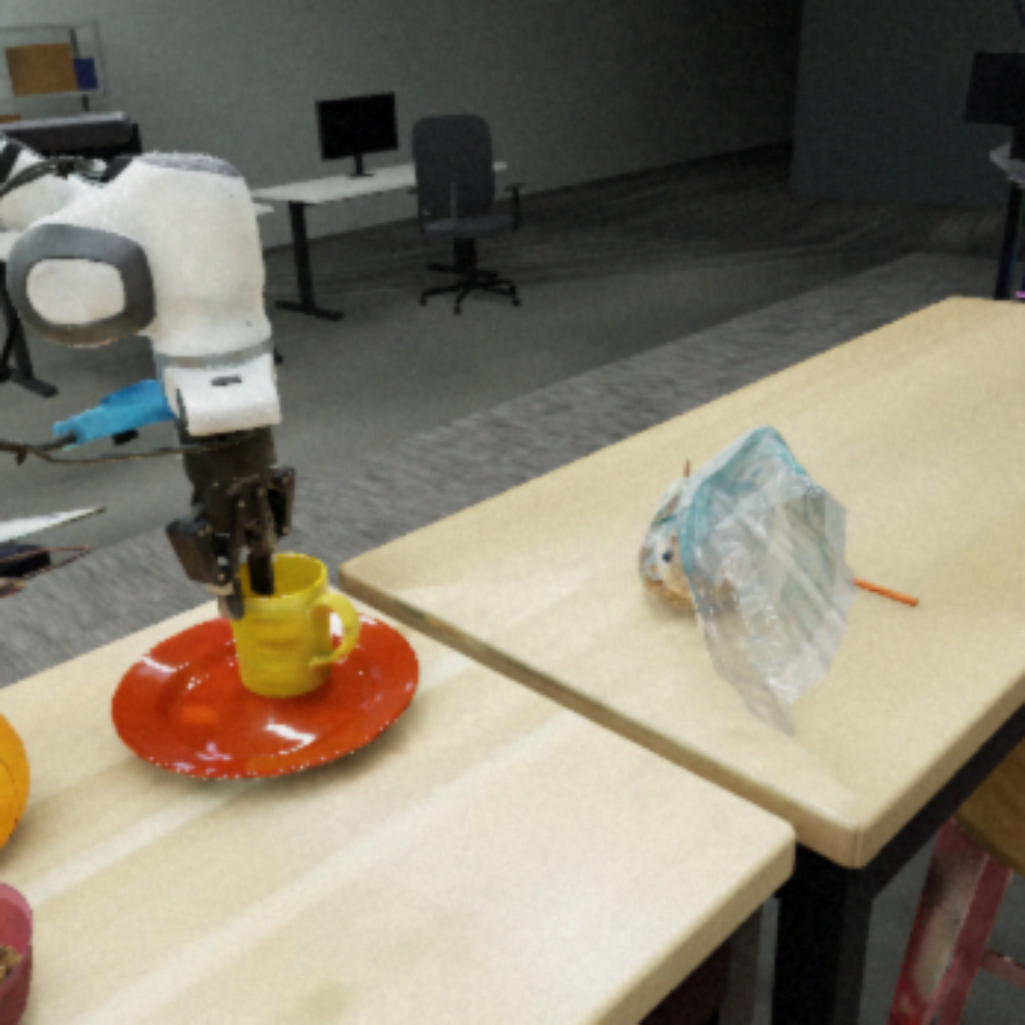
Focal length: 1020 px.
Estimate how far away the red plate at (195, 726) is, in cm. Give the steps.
Real size ~ 25.4 cm
Opposite edges: (112, 700), (414, 694)
Size in the image = sqrt((414 - 112)**2 + (700 - 694)**2) = 302 px
Depth = focal length * real size / size in the image = 1020 * 25.4 / 302 = 85.8 cm
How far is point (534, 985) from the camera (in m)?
0.590
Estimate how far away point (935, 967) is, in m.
1.220
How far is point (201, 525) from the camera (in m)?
0.753
